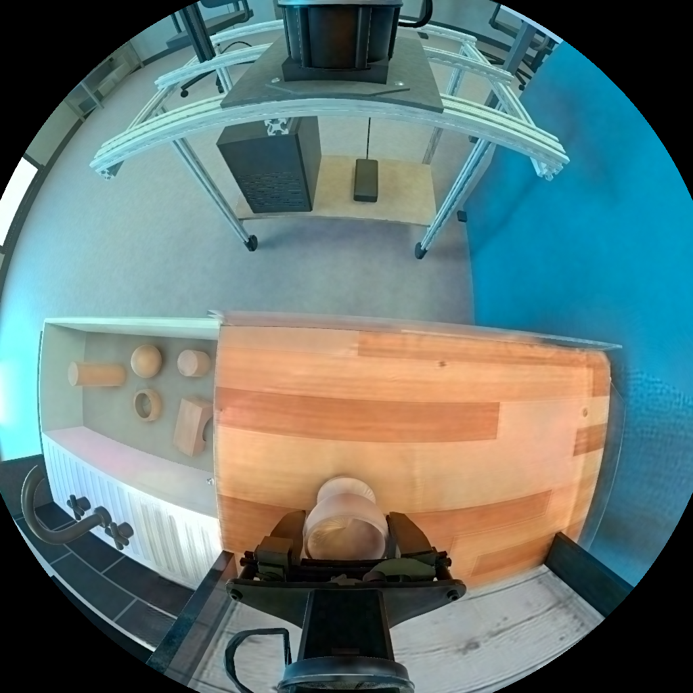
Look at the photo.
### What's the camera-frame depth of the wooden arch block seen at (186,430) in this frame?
0.234 metres

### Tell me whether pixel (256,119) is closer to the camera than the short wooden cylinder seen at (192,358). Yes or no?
yes

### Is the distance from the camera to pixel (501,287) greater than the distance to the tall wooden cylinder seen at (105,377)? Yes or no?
yes

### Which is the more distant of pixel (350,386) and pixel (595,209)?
pixel (595,209)

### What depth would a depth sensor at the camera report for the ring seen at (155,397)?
0.260 metres

